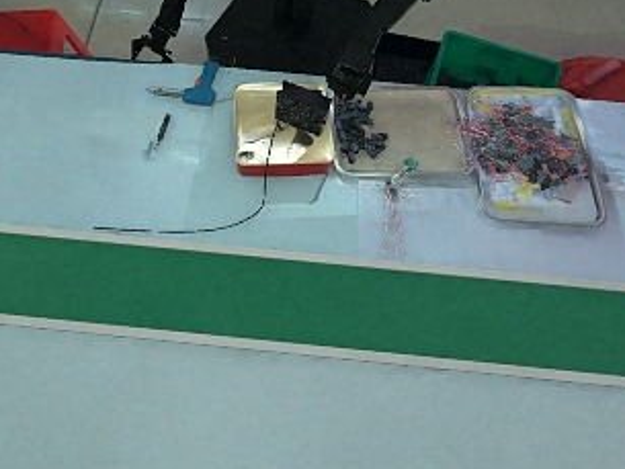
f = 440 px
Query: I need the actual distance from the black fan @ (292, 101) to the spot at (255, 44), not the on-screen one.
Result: Taking depth into account, the black fan @ (292, 101) and the spot at (255, 44) are 38.6 inches apart.
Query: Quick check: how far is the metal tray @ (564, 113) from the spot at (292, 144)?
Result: A straight line from the metal tray @ (564, 113) to the spot at (292, 144) would be 28.8 inches long.
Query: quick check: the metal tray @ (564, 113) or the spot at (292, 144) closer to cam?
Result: Looking at the metal tray @ (564, 113) and the spot at (292, 144), what sits nearer the lens is the spot at (292, 144).
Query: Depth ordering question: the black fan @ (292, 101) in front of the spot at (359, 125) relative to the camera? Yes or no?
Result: yes
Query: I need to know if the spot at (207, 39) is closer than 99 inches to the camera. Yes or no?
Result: yes
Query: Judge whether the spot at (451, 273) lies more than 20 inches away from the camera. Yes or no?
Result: yes
